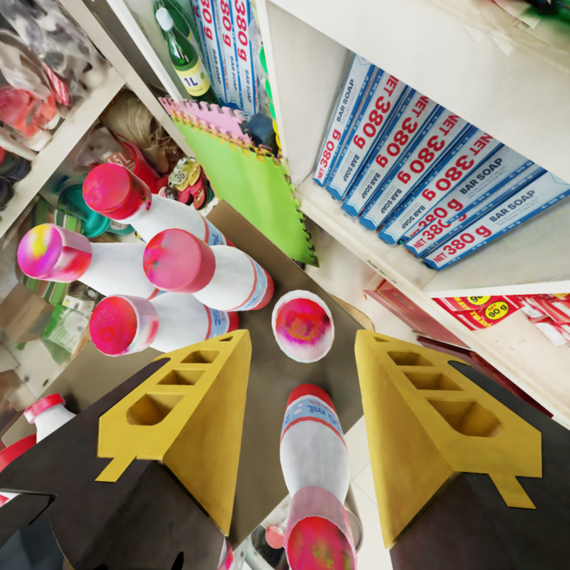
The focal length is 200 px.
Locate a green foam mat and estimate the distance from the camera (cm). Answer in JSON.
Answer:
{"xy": [242, 178], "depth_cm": 73.4}

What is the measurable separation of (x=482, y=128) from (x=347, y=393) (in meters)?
0.274

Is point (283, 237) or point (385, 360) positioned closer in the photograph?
point (385, 360)

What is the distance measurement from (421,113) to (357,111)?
0.146 m

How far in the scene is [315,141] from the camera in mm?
565

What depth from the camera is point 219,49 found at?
1.919 ft

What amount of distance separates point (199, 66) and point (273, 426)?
882 millimetres

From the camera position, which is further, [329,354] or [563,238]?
[563,238]

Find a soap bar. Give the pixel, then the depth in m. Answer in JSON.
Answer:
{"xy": [455, 172], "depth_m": 0.416}

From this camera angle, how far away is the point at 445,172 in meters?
0.426

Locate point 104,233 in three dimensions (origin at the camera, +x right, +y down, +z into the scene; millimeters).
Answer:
(-1198, -344, 1348)

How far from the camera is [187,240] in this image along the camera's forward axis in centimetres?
8.3

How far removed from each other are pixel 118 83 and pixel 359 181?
1.038 m

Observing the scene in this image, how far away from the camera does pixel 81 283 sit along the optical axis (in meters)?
1.279

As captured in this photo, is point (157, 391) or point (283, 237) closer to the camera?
point (157, 391)

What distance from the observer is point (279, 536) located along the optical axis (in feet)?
2.196

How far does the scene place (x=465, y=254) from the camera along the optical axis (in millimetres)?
530

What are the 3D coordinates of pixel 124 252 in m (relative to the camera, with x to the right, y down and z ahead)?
(-0.104, -0.021, 0.131)

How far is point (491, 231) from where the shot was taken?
1.526 ft

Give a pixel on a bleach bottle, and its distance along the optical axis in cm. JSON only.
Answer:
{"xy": [301, 342], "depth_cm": 8.6}
